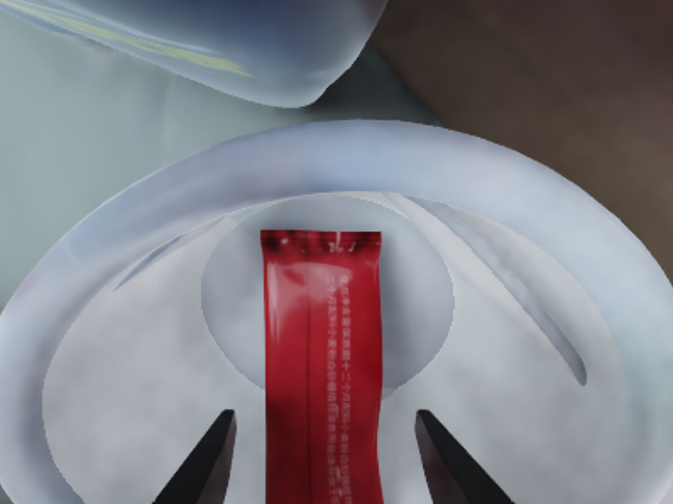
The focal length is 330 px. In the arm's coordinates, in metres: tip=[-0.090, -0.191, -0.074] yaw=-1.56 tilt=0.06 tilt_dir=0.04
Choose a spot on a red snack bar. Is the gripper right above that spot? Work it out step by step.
Red snack bar: pixel (330, 379)
Where the gripper would land: (324, 404)
Error right in the image ≈ 0.002 m
Error up in the image ≈ 0.009 m
Image right, in the arm's axes = (cos(yaw), sin(yaw)) = (cos(-1.56), sin(-1.56)) = (0.011, -1.000)
Image up, in the arm's axes = (-sin(yaw), cos(yaw)) = (1.000, 0.011)
Move = error right × image right + error up × image up = 0.002 × (0.011, -1.000) + 0.009 × (1.000, 0.011) = (0.009, -0.002) m
New position = tip + move = (-0.090, -0.191) + (0.009, -0.002) = (-0.081, -0.193) m
Length of the move = √(0.009² + (-0.002)²) = 0.009 m
Lined up (within 0.02 m)? 0.009 < 0.02, so yes
